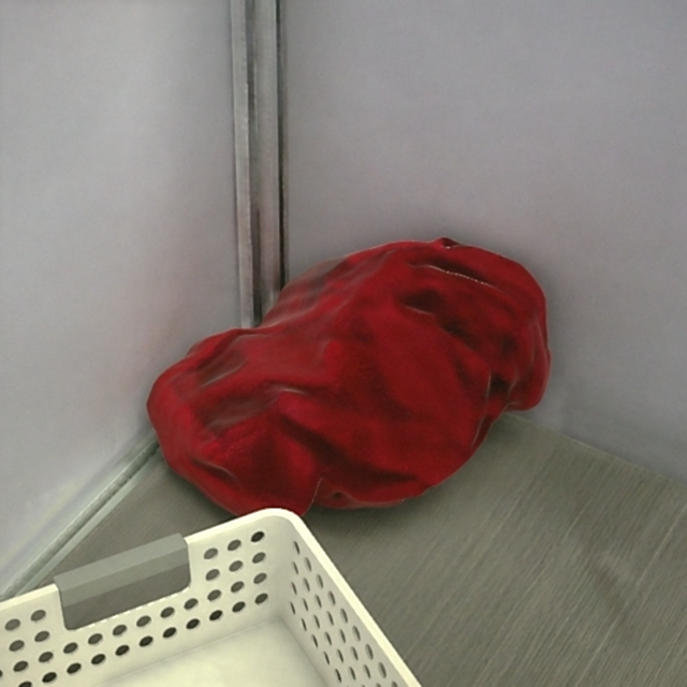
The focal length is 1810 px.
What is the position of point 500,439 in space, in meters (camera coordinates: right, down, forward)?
(0.107, 0.066, 1.238)

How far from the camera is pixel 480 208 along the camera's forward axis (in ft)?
3.903

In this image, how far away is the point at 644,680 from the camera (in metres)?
1.072

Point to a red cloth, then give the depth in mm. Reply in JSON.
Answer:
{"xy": [323, 368], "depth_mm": 1155}

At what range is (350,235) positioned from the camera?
1.271 meters

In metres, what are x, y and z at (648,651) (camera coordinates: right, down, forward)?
(0.183, 0.185, 1.089)

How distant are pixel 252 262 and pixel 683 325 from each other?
1.091ft

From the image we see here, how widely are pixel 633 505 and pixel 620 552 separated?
0.046 metres

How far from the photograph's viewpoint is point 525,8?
1093 mm

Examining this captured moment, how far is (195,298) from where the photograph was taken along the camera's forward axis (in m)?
1.286

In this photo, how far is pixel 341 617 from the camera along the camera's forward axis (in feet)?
3.346

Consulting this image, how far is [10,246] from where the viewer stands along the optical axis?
1058 mm

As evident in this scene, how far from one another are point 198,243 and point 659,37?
369 mm

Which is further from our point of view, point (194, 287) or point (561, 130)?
point (194, 287)

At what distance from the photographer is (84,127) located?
1088 mm

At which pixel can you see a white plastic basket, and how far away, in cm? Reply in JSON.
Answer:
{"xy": [246, 653], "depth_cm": 108.3}

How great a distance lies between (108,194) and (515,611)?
362mm

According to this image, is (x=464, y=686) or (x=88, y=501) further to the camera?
(x=88, y=501)
